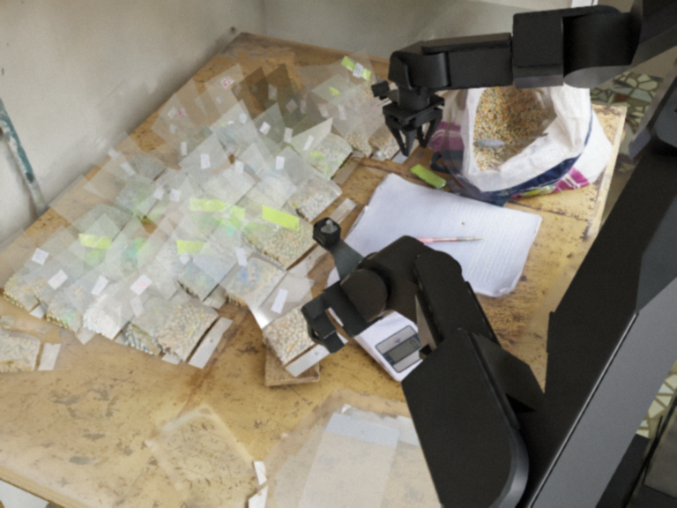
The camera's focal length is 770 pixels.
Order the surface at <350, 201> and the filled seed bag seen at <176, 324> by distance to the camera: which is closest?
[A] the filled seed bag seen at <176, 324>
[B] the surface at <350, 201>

A

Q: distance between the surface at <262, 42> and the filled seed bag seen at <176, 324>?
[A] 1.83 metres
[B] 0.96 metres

B

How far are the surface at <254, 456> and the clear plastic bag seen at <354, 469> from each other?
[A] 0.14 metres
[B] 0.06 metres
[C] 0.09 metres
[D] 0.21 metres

A

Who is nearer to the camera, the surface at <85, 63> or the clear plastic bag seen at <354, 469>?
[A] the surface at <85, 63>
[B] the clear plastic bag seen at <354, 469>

B

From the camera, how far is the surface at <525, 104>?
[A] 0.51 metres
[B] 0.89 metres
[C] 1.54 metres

C

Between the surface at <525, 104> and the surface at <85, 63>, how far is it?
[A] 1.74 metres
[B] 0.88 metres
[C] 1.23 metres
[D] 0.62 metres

B

